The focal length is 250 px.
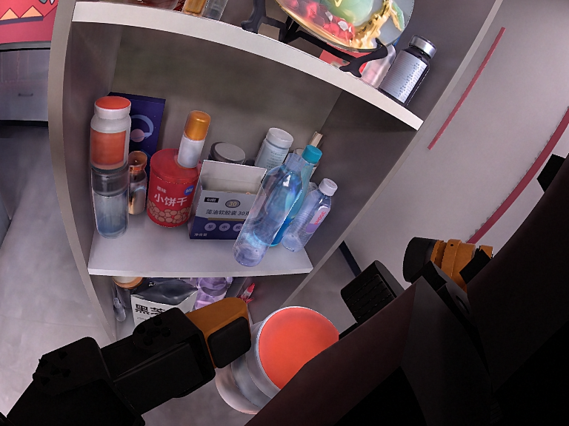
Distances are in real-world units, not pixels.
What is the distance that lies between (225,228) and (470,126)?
1.518 metres

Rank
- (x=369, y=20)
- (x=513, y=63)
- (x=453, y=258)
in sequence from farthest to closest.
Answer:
1. (x=513, y=63)
2. (x=453, y=258)
3. (x=369, y=20)

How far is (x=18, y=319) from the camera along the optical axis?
635 millimetres

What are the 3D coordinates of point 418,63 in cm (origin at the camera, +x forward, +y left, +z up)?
(28.0, -19.2, 21.3)

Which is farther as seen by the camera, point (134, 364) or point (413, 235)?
point (413, 235)

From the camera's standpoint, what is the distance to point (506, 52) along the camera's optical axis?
2.847 feet

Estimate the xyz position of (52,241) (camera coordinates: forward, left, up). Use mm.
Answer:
(1007, 1324, -163)

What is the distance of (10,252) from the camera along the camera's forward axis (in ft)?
2.594

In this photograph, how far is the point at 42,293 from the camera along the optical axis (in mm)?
797

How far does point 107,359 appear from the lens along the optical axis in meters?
0.070

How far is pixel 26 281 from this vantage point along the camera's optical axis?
773mm

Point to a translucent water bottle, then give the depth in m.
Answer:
(288, 180), 0.351 m

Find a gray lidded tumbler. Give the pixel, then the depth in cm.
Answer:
(110,220), 34.2 cm

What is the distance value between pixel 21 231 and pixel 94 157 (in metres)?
1.453

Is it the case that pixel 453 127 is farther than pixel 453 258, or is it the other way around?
pixel 453 127

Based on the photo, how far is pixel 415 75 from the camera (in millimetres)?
292

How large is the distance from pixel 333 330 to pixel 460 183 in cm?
152.7

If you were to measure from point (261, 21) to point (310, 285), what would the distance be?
1605mm

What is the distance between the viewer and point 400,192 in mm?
1631
